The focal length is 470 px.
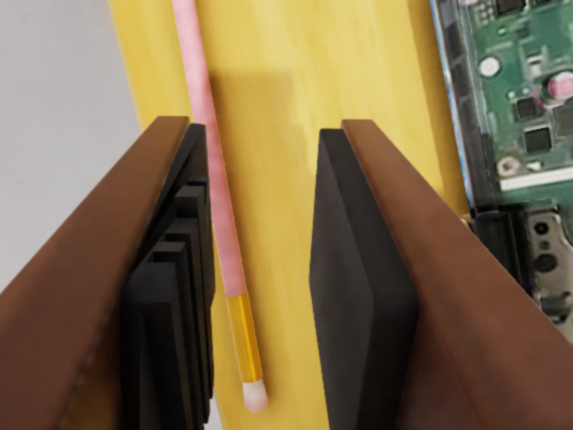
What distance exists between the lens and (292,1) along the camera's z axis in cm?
13.9

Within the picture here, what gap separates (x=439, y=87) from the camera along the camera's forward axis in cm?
12.8

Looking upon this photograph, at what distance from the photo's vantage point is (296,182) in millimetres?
150

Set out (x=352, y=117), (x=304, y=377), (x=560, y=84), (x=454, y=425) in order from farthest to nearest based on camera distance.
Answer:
(x=304, y=377)
(x=352, y=117)
(x=560, y=84)
(x=454, y=425)

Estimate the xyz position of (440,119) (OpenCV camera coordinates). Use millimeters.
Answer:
(42, -26, 130)

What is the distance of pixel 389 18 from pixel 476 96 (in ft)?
0.112

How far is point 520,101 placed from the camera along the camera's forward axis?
10.9 centimetres

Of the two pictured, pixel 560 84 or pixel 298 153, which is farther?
pixel 298 153

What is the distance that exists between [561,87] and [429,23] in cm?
3.9

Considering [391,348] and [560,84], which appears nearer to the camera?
[391,348]

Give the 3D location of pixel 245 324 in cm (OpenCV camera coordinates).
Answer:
(-1.4, 3.7, 16.1)

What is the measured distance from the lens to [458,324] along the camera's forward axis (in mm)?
28

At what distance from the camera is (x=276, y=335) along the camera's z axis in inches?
6.48

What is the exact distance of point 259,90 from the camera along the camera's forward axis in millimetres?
148

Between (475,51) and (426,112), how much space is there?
0.022 m

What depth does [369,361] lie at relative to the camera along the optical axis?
3.4 cm

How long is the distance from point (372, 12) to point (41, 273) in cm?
12.3
